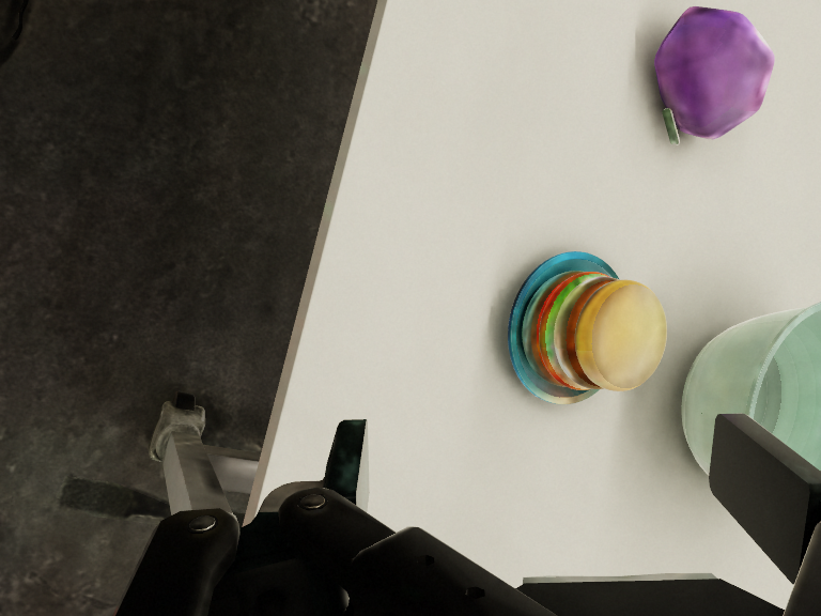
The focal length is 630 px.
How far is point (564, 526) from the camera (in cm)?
42.8
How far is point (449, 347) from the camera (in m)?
0.39
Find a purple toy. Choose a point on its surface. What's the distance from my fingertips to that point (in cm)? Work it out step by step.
Where the fingertips would meet: pixel (532, 431), depth ≈ 17.0 cm
Purple toy: pixel (718, 68), depth ≈ 40.0 cm
Ahead = object depth - fingertip depth = 40.0 - 17.0 = 23.0 cm
Right of the fingertips ≈ 16.3 cm
Down from the fingertips ≈ -18.5 cm
Straight-line distance = √(ahead² + right² + down²) = √(23.0² + 16.3² + (-18.5)²) = 33.7 cm
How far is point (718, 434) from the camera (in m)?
0.15
